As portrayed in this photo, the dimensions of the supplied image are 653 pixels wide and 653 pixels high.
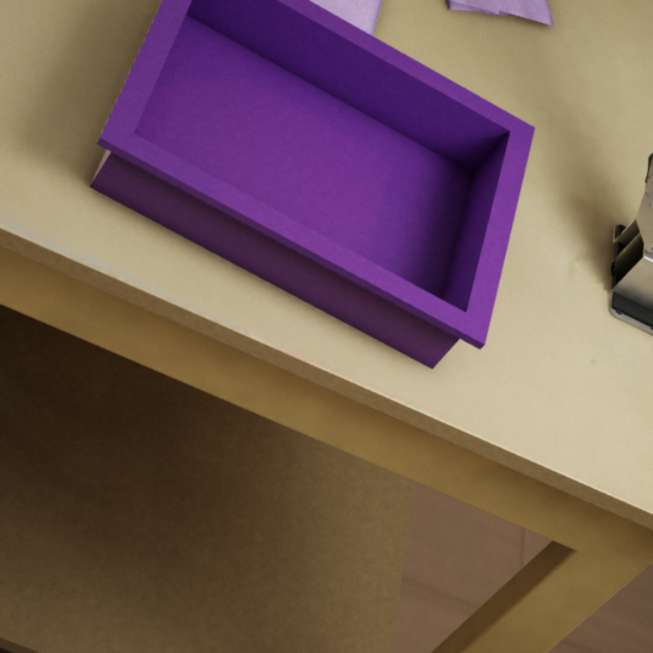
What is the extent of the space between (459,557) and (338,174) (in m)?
0.989

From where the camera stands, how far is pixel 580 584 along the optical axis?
186.0cm

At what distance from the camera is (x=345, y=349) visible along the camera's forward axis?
1.683m

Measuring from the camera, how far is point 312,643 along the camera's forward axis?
88.18 inches

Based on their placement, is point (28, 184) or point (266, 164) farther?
point (266, 164)

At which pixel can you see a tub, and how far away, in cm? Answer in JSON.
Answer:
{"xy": [362, 159], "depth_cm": 181.8}

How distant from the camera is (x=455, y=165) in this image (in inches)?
73.65

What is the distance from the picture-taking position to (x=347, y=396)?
1680 mm

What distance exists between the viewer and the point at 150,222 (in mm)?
1663

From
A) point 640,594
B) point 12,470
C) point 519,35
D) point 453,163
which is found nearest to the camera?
point 453,163

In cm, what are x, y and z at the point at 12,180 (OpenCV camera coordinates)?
(-24.4, -11.3, 162.1)

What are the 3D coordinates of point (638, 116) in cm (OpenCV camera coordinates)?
(30.5, -20.6, 204.9)

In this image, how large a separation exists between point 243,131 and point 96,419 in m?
0.602

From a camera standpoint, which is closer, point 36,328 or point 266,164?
point 266,164

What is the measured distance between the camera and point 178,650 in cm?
215.5

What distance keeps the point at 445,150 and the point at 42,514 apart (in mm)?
619

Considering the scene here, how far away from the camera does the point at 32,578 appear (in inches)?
83.60

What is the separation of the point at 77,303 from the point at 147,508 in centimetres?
60.7
